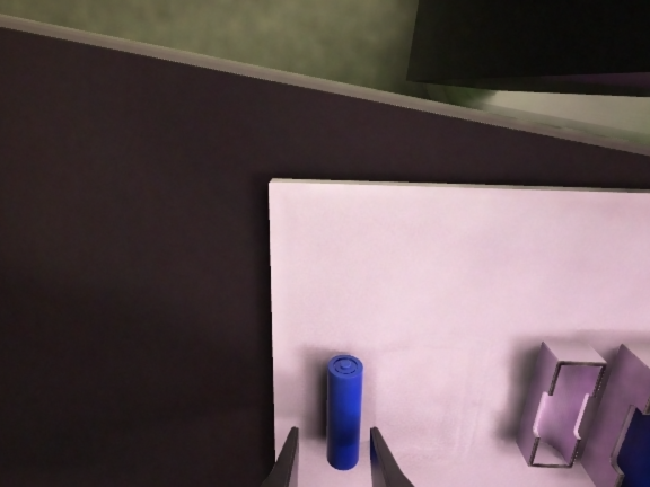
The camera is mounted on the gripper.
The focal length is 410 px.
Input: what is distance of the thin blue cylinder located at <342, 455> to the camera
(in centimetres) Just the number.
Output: 17.2
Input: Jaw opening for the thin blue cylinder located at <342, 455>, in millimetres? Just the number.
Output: 14
